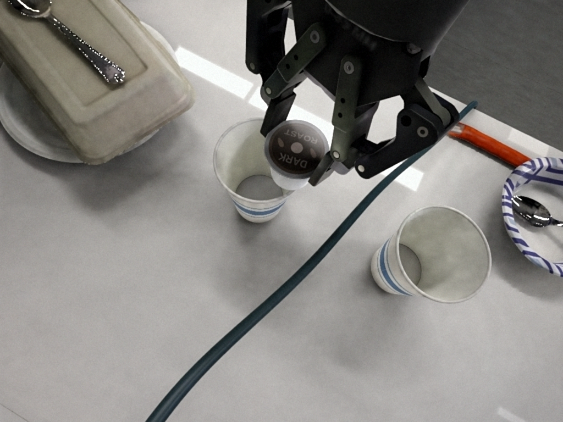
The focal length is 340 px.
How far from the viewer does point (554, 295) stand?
417 millimetres

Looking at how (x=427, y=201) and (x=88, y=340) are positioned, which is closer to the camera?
(x=88, y=340)

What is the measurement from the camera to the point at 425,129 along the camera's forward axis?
16.5cm

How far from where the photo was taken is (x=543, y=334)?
1.320 feet

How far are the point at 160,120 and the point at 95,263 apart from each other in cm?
18.0

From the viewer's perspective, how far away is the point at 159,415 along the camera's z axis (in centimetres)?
16.8

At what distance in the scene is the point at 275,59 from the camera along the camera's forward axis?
8.92 inches

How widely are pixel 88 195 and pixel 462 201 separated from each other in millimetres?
472

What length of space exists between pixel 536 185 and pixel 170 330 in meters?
0.501

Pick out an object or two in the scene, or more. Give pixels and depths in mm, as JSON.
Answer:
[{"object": "metal spoon", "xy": [526, 205], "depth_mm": 444}, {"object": "orange stick pack", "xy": [514, 154], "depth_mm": 458}, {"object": "small plastic coffee pod", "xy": [294, 170], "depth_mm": 252}, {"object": "patterned paper cup", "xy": [455, 265], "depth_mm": 346}]

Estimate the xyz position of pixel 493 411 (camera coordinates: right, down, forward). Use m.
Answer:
(0.234, 0.221, 0.374)

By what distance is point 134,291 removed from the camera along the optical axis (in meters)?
0.384

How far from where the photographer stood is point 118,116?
0.353 metres

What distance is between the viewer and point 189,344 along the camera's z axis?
1.220 feet

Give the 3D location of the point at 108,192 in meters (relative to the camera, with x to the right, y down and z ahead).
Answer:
(-0.212, -0.023, 0.415)

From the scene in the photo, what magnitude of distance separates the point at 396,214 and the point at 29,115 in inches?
18.96

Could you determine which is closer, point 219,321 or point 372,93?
point 372,93

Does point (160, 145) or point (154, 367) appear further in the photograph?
point (160, 145)
